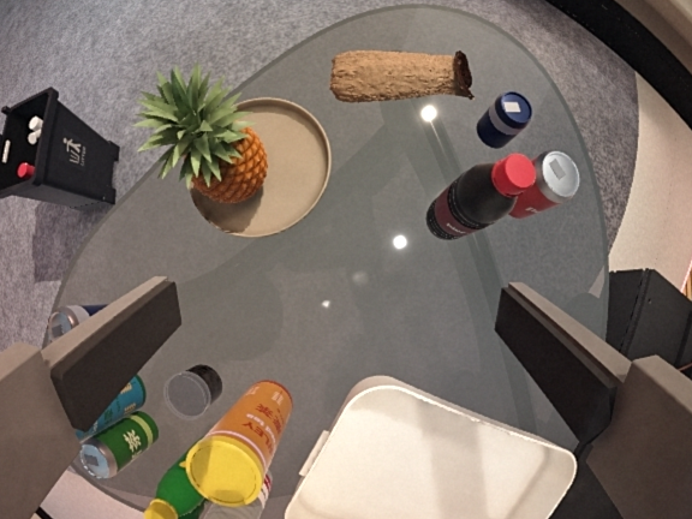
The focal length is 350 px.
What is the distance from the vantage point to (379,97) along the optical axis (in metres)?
0.440

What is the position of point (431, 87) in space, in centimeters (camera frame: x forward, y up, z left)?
(43.7, 24.4, -12.1)

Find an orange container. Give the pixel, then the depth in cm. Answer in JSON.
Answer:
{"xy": [264, 411], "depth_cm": 33.2}

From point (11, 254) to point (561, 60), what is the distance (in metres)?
2.050

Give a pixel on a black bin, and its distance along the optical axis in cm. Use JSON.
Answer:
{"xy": [70, 165], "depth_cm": 62.4}

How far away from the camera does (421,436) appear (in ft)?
1.405

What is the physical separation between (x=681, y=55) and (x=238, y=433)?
1637 millimetres

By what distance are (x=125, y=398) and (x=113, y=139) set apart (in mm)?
844

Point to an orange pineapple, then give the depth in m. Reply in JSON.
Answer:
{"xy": [226, 174], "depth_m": 0.343}

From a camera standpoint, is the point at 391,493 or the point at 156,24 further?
the point at 156,24

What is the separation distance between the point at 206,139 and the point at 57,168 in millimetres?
620

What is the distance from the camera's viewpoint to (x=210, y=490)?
0.773 ft

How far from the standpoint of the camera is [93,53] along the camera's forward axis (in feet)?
2.893

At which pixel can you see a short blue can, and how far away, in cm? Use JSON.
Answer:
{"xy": [501, 112], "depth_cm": 37.7}

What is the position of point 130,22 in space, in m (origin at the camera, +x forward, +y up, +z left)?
(0.891, 0.874, 0.802)

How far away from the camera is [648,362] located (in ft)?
0.117

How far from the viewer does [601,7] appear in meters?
0.763

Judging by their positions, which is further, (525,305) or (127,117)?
(127,117)

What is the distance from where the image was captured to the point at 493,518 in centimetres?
41.7

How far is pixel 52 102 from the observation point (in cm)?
51.7

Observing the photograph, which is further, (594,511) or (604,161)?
(604,161)
